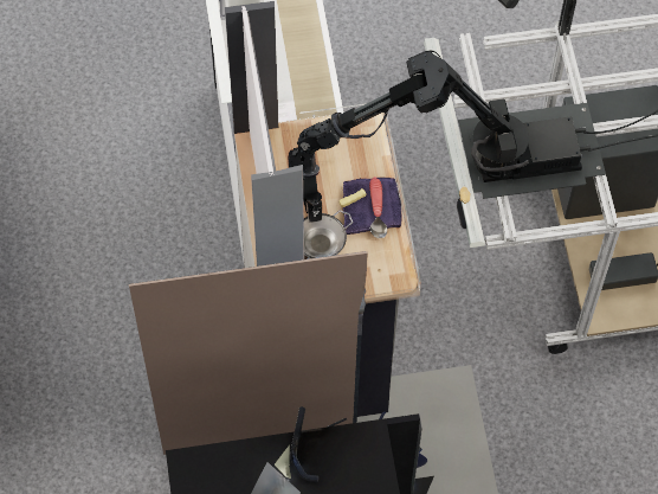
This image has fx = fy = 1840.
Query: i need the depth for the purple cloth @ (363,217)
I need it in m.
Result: About 3.45 meters
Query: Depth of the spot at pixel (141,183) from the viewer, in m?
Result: About 4.18 meters
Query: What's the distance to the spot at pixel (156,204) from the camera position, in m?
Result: About 4.15 meters
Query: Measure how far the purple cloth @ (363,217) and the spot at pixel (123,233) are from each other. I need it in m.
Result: About 0.85 meters
